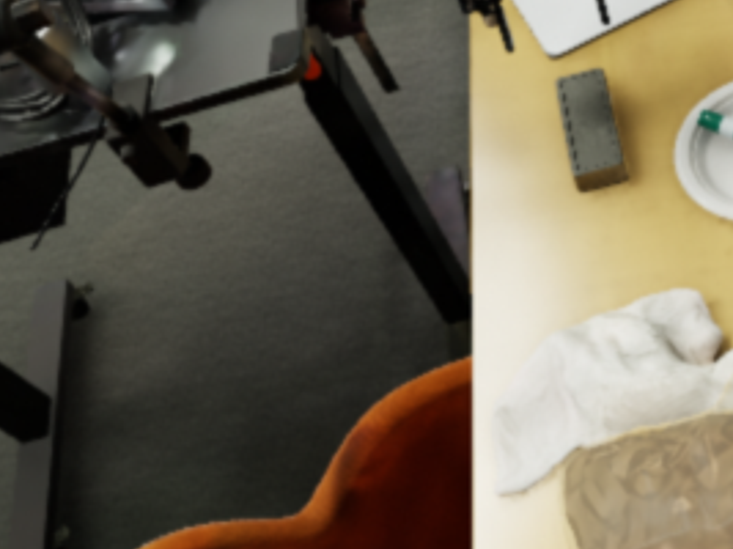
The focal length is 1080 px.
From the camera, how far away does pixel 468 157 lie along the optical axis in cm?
210.8

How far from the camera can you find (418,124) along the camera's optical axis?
2203 millimetres

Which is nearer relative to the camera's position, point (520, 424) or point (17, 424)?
point (520, 424)

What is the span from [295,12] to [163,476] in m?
1.134

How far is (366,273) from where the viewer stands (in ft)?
6.716

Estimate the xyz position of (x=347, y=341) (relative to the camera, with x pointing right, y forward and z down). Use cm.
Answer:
(-3.0, 197.8, 12.2)

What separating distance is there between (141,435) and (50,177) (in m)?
0.886

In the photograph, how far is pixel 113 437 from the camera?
6.755 feet

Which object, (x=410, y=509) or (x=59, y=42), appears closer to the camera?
(x=59, y=42)

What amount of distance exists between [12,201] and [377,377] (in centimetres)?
83.6

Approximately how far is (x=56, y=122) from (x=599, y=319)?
540mm

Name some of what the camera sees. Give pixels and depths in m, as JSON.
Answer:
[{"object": "black eraser", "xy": [599, 141], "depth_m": 1.014}]

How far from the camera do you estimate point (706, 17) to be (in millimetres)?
1081

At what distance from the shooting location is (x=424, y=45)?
232.1 cm

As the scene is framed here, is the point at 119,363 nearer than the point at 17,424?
No

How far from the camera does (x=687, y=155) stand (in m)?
0.982

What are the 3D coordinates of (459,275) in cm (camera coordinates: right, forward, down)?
(15.4, 177.8, 0.2)

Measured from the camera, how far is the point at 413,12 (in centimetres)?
238.8
